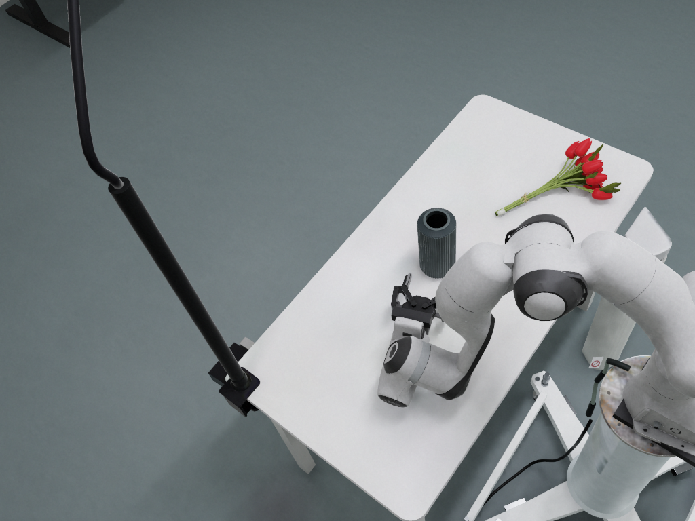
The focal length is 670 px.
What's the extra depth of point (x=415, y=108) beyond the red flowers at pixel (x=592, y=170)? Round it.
Approx. 141 cm

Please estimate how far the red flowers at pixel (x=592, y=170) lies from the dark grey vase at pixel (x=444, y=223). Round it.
Approx. 44 cm

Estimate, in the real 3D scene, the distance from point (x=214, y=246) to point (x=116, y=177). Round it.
Approx. 187 cm

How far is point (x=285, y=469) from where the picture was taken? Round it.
Approx. 229 cm

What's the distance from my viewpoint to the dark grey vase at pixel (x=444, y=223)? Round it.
Approx. 170 cm

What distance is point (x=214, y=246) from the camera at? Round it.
Approx. 288 cm

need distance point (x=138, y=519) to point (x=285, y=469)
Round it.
Approx. 52 cm

